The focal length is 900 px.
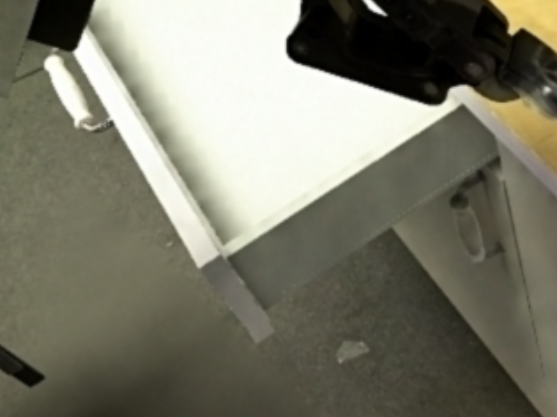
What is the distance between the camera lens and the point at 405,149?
2.220ft

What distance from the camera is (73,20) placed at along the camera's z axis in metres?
0.240

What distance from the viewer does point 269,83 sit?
0.858 meters

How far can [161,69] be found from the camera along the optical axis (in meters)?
0.916

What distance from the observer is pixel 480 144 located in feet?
2.353

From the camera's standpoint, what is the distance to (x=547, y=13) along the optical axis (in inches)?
24.49

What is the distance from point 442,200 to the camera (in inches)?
39.66
